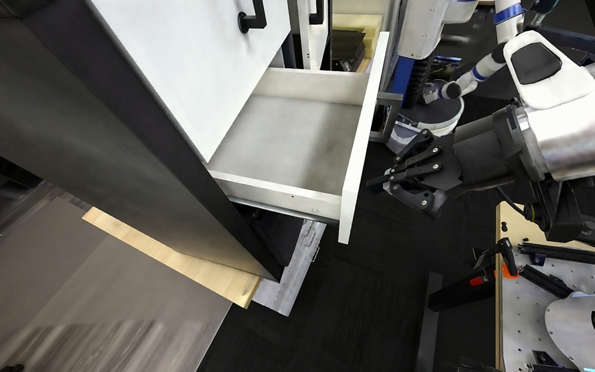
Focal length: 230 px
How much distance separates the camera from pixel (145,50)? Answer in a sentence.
From the viewpoint of this photo, pixel (145,50) is 178 millimetres away.
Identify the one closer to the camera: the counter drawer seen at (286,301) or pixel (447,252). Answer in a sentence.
Of the counter drawer seen at (286,301) and pixel (447,252), the camera is closer to the counter drawer seen at (286,301).
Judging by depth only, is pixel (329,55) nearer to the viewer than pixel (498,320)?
No.
